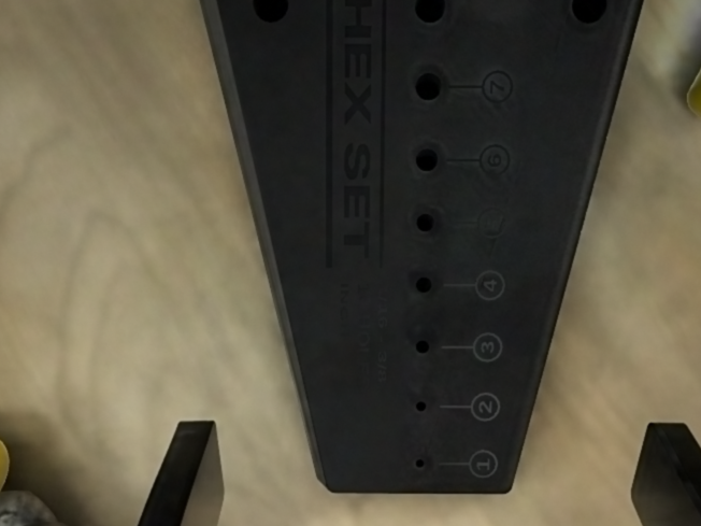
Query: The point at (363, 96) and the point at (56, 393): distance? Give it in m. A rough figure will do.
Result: Roughly 0.12 m.
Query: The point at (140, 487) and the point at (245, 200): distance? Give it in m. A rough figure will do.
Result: Roughly 0.09 m.
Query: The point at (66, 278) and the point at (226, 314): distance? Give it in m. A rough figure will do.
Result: Roughly 0.05 m.
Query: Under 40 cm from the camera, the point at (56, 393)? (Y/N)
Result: Y
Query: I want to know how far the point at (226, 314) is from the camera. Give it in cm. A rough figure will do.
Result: I'd estimate 19 cm.
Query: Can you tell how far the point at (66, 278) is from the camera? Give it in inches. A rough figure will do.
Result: Maybe 8 in.
